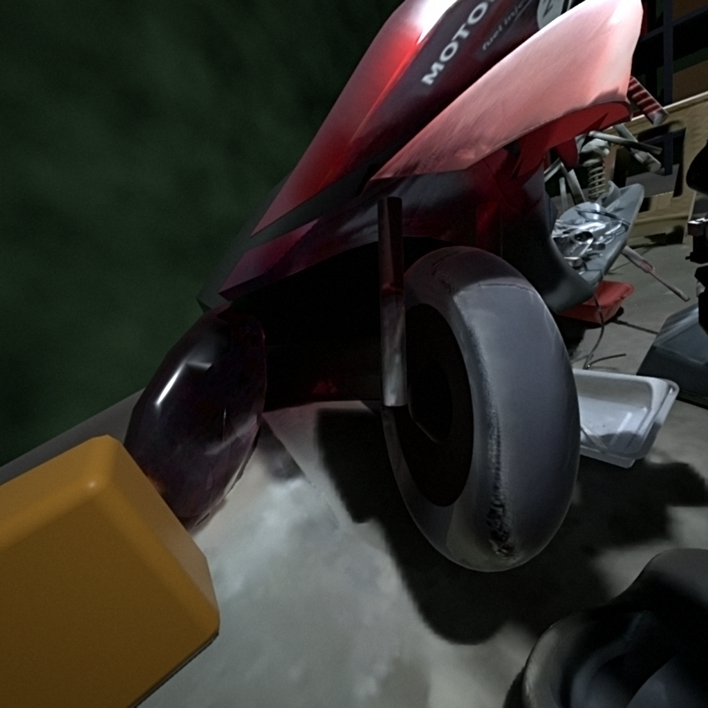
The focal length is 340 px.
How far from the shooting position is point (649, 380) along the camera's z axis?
2.052 ft

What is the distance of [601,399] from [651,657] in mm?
458

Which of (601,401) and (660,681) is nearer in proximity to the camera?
(660,681)

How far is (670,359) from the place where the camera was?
630mm

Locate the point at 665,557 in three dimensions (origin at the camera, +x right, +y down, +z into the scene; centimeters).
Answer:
(33.7, 22.1, 37.1)

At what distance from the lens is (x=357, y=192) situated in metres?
0.869

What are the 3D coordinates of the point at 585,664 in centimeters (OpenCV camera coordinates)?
(22.6, 30.3, 33.5)

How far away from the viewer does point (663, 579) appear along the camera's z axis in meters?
0.342

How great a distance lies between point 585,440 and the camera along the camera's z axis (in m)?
0.613

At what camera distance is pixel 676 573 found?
34.5cm

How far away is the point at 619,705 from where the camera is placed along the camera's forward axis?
12.43 inches

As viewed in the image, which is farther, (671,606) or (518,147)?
(518,147)

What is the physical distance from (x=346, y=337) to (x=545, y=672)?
0.805 metres

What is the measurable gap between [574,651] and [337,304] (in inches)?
27.91

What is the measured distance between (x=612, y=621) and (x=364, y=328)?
27.49 inches

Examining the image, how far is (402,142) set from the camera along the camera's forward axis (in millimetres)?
843
